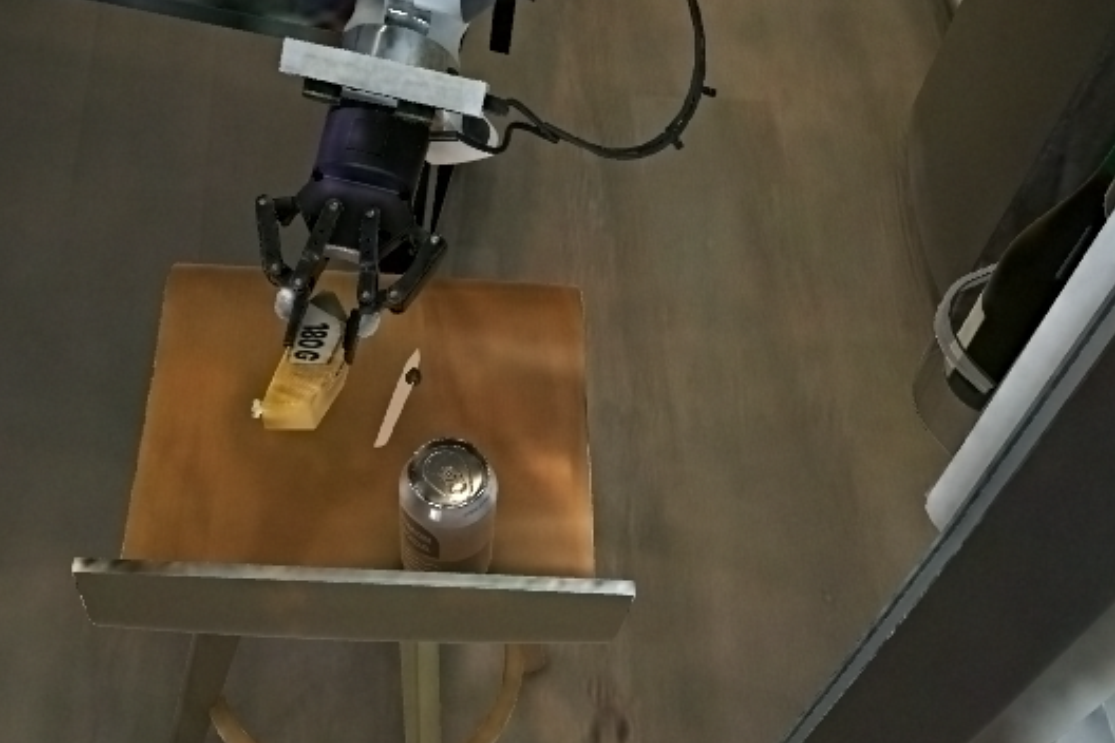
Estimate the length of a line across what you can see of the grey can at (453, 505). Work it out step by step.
True size ~ 6.4 cm
Opposite edges: (399, 505), (495, 505)
Apparent size = 495 - 399 = 96 px
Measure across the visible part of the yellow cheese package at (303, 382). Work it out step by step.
True size ~ 9.3 cm
Opposite edges: (279, 428), (344, 310)
Apparent size = sqrt((344 - 279)**2 + (428 - 310)**2) = 135 px
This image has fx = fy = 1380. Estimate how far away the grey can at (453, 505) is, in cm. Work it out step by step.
Distance = focal length * true size / apparent size = 1380 * 6.4 / 96 = 92.0 cm
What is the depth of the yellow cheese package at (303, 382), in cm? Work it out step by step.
Distance = focal length * true size / apparent size = 1380 * 9.3 / 135 = 95.1 cm
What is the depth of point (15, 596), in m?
1.595
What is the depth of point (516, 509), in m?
1.033
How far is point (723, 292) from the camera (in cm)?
195.9
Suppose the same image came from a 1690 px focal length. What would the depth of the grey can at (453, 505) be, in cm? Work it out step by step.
Distance = focal length * true size / apparent size = 1690 * 6.4 / 96 = 112.7 cm
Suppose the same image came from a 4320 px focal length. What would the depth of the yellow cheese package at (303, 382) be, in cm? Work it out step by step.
Distance = focal length * true size / apparent size = 4320 * 9.3 / 135 = 297.6 cm
